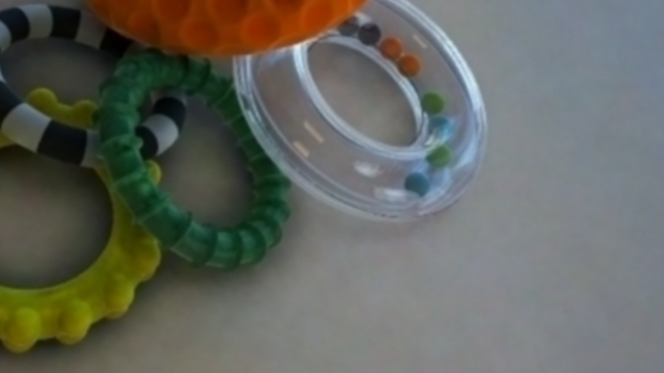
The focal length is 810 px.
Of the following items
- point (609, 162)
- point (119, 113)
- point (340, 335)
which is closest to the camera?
point (119, 113)

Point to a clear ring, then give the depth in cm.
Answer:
[264,84], 21.5 cm

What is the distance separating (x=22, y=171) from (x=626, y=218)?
7.72 inches

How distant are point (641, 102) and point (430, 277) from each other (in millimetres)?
128

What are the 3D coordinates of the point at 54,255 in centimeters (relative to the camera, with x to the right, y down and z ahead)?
(-7.0, 1.7, 20.3)

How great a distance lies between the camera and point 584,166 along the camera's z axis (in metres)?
0.288

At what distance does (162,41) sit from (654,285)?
17.7 centimetres

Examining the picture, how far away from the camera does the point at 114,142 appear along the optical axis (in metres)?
0.187

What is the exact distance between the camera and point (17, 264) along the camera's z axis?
199 mm

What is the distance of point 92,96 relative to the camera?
22.8 cm

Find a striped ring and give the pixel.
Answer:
[28,22]

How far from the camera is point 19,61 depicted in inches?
8.82

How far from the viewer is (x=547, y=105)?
0.968 feet

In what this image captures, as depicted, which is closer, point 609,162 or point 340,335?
point 340,335

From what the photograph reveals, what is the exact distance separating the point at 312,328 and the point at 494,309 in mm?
58

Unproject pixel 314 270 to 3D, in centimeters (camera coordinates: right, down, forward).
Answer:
(-0.5, 2.3, 22.9)

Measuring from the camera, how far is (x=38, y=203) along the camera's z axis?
20.8 cm

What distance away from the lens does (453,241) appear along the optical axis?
0.826 ft

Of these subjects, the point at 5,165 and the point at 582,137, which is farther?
the point at 582,137
